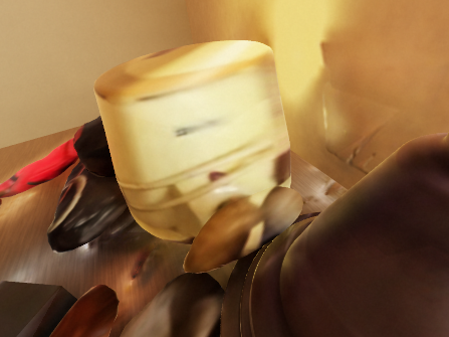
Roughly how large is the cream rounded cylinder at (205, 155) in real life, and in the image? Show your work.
Real span: about 17.7 cm
Opposite edges: (116, 178), (288, 134)
Apparent span = sqrt((288 - 116)^2 + (178 - 134)^2) = 178 px
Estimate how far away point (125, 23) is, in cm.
98.5
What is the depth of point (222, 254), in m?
0.169
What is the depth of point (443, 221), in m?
0.066
